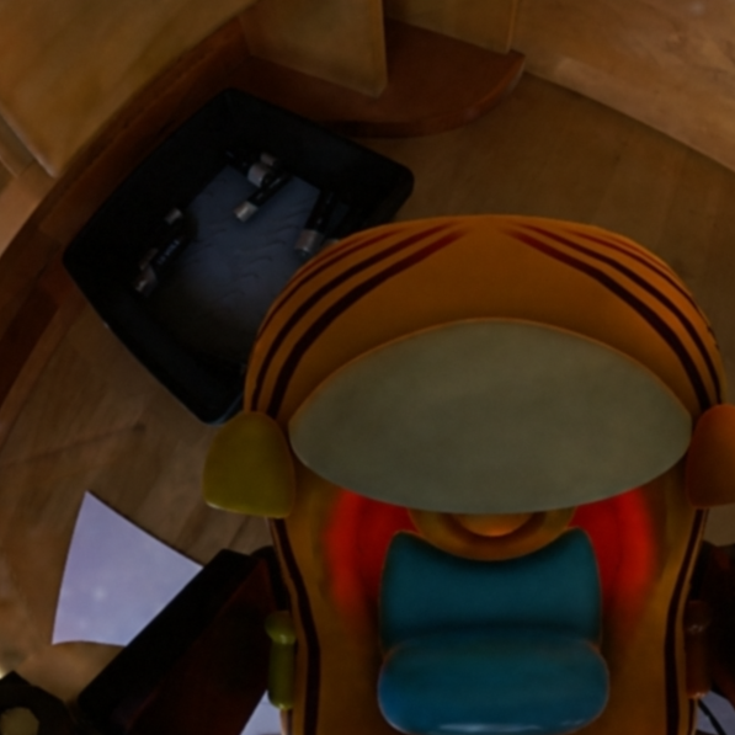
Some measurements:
the battery located at (331, 198) depth from viewpoint: 273 millimetres
farther of the spot at (123, 581) and the spot at (245, 650): The spot at (123, 581)
camera range gap the spot at (222, 270) over the orange toy car located at (564, 392): 243 millimetres
the spot at (253, 718) range from camera: 209 millimetres
farther one between the spot at (208, 185) and the spot at (589, 723): The spot at (208, 185)
the spot at (395, 730) range from camera: 47 millimetres
